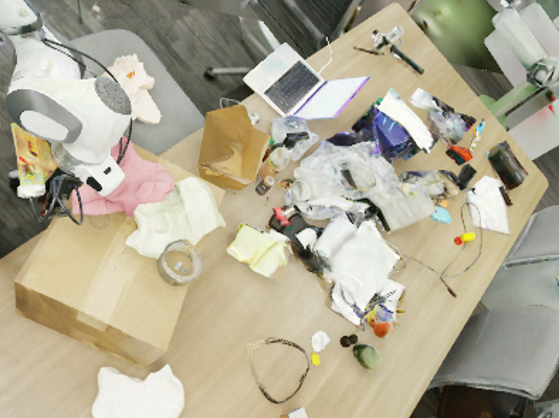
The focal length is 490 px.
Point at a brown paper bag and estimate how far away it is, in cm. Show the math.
Location: (231, 139)
Edge pixels: (227, 188), (242, 105)
Size in pixels = sqrt((242 - 227)^2 + (188 - 105)^2) = 84 px
True size ≈ 27.2 cm
Depth = focal length * true size / size in pixels = 490 * 27.2 / 84 = 158.7 cm
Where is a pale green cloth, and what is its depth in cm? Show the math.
Location: (190, 213)
Edge pixels: (131, 246), (213, 195)
Size in pixels = sqrt((213 - 131)^2 + (246 - 195)^2) = 97 px
True size ≈ 24.9 cm
Depth = focal length * true size / size in pixels = 490 * 24.9 / 97 = 125.8 cm
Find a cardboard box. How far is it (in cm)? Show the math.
Location: (75, 277)
Edge pixels: (35, 247), (180, 310)
Size in pixels = sqrt((180 - 35)^2 + (310 - 247)^2) = 158 px
True size ≈ 34.0 cm
Depth = focal length * true size / size in pixels = 490 * 34.0 / 158 = 105.4 cm
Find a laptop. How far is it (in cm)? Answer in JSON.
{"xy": [277, 80], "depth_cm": 187.2}
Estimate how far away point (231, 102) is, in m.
1.744
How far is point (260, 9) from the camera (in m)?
2.461
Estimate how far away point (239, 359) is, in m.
1.467
